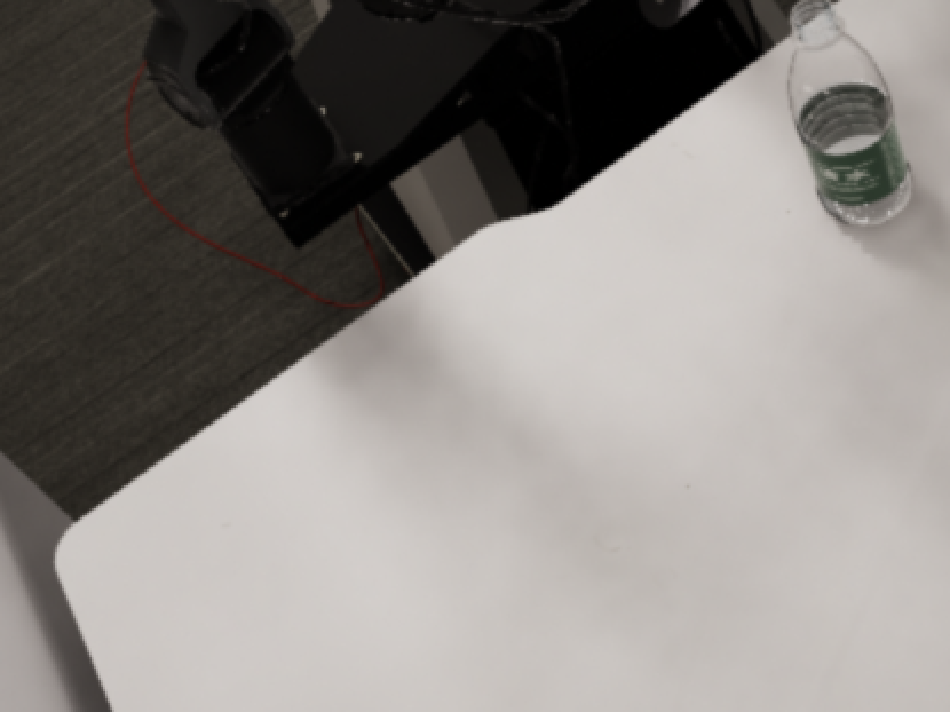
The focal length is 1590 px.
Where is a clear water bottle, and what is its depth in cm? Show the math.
Pixel: (848, 127)
Edge pixels: (796, 125), (890, 95)
Apparent size = √((890 - 796)² + (125 - 95)²) = 99 px
True size ≈ 5.9 cm
Distance from the camera = focal length · true size / apparent size = 1590 · 5.9 / 99 = 94.8 cm
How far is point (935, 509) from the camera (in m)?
0.904
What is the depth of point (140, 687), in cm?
104.1
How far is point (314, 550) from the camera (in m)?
1.058
